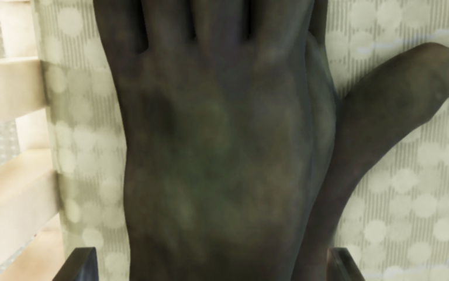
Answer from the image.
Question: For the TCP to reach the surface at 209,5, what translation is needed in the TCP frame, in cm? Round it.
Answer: 0 cm to the left, 10 cm up and 1 cm forward to get there.

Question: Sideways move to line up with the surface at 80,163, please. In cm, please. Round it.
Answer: Best guess: 8 cm to the left.

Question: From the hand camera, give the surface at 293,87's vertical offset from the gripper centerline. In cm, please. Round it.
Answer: 7 cm up in the tool frame.

